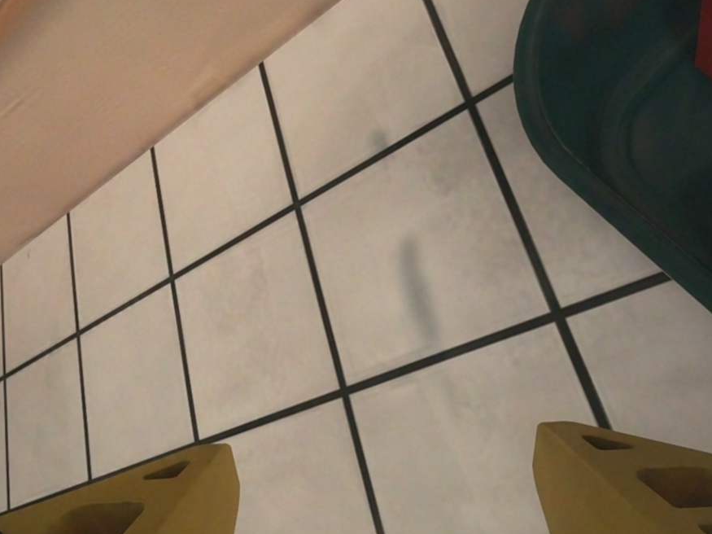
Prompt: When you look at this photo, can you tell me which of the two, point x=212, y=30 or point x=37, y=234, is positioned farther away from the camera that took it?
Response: Point x=37, y=234.

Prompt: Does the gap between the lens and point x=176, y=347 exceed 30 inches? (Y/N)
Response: N.

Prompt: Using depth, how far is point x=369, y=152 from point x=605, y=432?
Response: Roughly 7.4 inches.

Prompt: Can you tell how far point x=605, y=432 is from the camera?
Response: Roughly 3.1 inches.

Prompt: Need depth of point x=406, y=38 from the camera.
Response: Roughly 9.6 inches.

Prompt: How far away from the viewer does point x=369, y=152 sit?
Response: Roughly 9.6 inches.

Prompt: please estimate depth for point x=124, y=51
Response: Roughly 10.7 inches.

